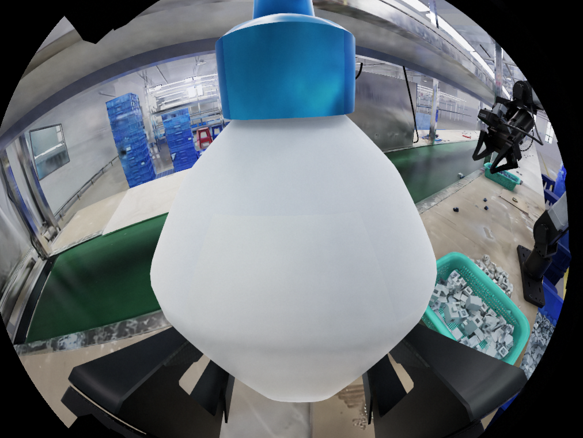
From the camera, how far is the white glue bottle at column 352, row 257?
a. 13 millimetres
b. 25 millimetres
b.
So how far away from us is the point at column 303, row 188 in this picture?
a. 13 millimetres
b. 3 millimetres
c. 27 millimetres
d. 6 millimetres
c.
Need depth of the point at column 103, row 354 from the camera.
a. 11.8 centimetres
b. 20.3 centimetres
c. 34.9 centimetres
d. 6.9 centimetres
b.
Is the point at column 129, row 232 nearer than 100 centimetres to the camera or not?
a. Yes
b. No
a.
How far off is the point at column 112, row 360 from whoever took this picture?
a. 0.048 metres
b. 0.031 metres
b.
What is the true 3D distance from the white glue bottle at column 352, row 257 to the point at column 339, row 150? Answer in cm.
1.5 centimetres
